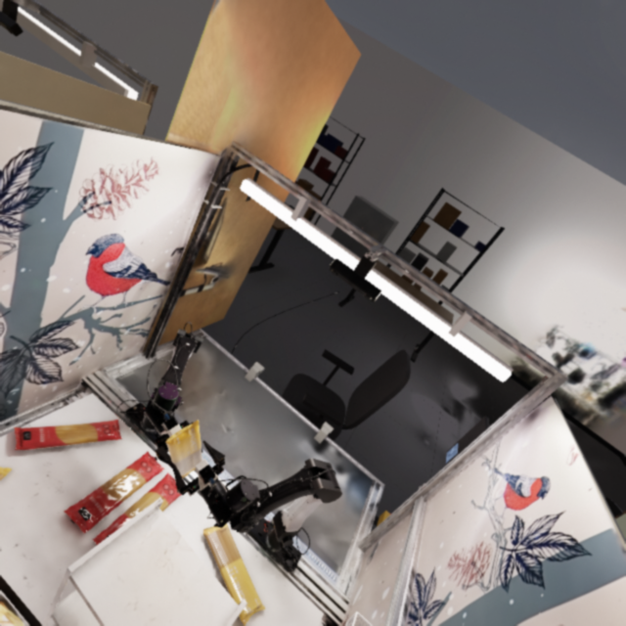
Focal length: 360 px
Relative to the camera, the red pasta bag at (126, 483) sits at a depth of 1.137 meters.
Measured from the camera, the yellow pasta bag at (223, 535) is 1.166 meters away.
In this image, the depth of the spot at pixel (538, 556) is roughly 0.673 meters.
Measured from the camera, the spot at pixel (458, 590) is 0.802 meters away.
Seen from the camera, the spot at pixel (363, 469) lies at a depth of 1.785 meters.
Between the spot at pixel (286, 419) and the spot at pixel (406, 578), the one that comes first in depth is the spot at pixel (406, 578).
